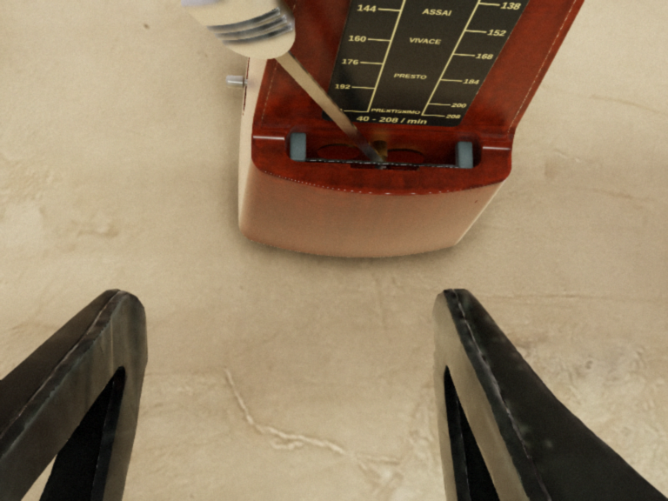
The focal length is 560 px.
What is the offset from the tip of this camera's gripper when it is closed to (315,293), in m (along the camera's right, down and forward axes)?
(0.002, 0.006, 0.115)

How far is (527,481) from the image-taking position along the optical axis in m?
0.062

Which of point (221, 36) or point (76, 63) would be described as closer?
point (221, 36)

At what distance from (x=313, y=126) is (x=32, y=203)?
0.124 metres

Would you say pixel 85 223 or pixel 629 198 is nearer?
pixel 85 223

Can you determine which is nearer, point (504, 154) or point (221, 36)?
point (221, 36)

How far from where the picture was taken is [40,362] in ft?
0.275

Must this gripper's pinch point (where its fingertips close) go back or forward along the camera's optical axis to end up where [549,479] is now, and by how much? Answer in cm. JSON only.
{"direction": "back", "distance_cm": 4.8}

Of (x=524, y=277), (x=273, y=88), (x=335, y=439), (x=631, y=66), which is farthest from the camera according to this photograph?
(x=631, y=66)

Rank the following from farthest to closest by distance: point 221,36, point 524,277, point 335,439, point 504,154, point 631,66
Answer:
1. point 631,66
2. point 524,277
3. point 335,439
4. point 504,154
5. point 221,36

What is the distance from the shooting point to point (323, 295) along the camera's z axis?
0.226m

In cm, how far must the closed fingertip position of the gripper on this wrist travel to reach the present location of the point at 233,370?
11.6

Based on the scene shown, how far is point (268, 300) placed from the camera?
223 mm

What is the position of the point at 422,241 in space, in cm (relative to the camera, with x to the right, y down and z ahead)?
(3.4, -0.3, 21.5)

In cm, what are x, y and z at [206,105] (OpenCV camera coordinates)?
(-5.3, -6.0, 23.3)

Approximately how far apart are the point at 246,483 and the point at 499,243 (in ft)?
0.459

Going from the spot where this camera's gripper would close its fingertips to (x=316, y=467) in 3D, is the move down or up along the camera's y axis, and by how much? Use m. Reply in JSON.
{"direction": "down", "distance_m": 0.072}

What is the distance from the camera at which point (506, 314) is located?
0.234 m

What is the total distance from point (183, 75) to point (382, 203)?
0.114 meters

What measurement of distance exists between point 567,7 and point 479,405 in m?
0.091

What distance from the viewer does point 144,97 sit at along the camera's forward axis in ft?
0.756

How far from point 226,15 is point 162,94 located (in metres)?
0.147

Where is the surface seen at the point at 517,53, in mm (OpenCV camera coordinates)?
(44, -48, 136)

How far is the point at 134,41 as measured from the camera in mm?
234

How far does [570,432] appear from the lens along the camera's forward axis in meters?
0.069

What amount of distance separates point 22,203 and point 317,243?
115 mm

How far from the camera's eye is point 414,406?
0.733ft
